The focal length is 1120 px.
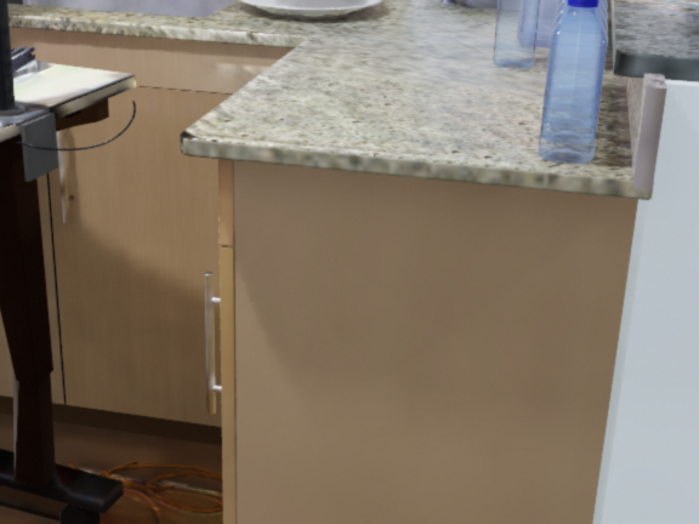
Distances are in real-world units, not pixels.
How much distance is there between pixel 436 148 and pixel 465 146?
3.6 cm

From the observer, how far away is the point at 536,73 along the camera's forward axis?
5.185 feet

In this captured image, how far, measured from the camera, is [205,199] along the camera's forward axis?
1.928 m

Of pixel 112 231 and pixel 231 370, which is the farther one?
pixel 112 231

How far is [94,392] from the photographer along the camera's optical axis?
2.130m

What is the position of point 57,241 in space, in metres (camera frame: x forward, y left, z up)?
(2.021, 0.529, 0.036)

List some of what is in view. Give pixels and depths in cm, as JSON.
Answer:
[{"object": "cabinet panel", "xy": [223, 194], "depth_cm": 131.6}, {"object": "water bottle", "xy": [521, 46], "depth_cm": 158.2}]

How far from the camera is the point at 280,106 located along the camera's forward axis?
4.512ft

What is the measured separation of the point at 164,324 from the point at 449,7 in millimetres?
778

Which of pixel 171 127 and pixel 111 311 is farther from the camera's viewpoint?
pixel 111 311

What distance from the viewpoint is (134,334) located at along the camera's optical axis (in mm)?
2062

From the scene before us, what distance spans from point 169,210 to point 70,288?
0.262m

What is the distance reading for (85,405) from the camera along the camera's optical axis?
214.6 cm

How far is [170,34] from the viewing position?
1.814 metres

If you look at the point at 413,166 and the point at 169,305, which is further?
the point at 169,305

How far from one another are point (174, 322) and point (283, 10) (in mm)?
593

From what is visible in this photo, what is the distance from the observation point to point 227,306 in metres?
1.372

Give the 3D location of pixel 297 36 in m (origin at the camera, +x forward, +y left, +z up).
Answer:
(1.773, 0.082, 0.357)
